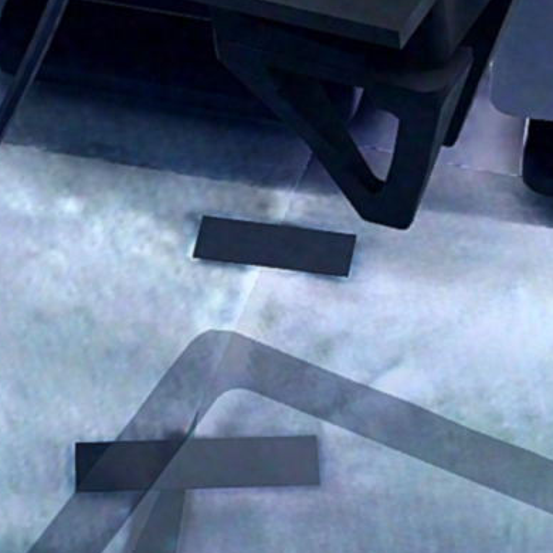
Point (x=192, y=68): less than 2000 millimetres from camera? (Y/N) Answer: Y.
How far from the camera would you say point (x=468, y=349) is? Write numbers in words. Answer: One thousand seventy-six millimetres.
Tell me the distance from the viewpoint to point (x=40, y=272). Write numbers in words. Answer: One thousand ninety-six millimetres.
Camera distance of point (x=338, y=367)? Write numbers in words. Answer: One thousand seventy millimetres.
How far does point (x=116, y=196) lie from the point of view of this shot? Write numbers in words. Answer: One thousand one hundred twenty-one millimetres.
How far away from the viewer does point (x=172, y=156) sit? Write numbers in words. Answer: One thousand one hundred thirty-four millimetres.
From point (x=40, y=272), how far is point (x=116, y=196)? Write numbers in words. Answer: Forty-one millimetres.
